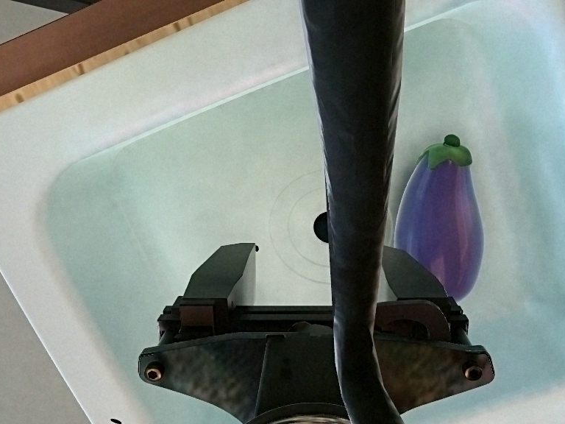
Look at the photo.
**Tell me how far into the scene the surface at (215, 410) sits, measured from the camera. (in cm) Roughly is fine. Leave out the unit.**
26

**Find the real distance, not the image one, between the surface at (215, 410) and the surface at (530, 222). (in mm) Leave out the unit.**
193

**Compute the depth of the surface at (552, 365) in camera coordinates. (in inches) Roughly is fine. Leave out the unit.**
8

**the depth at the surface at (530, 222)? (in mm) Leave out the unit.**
229

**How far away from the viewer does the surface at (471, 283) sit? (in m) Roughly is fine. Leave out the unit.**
0.21

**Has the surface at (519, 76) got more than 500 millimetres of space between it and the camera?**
No

